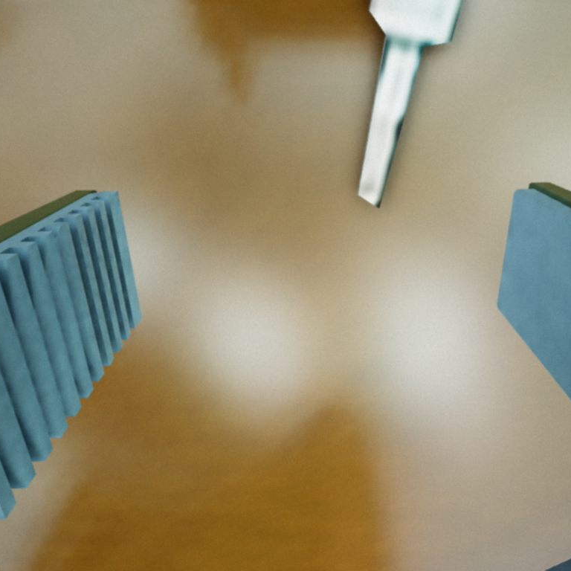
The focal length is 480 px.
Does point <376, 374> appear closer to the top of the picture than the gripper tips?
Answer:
No.
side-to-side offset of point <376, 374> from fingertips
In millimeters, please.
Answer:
Laterally, point <376, 374> lies away from the gripper tips by 28 mm to the right.
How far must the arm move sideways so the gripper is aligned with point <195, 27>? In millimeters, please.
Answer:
The lateral shift required before the jaws line up with point <195, 27> is 33 mm to the left.
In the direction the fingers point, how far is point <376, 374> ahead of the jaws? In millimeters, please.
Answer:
The along-axis distance from the fingertips to point <376, 374> works out to 101 mm.
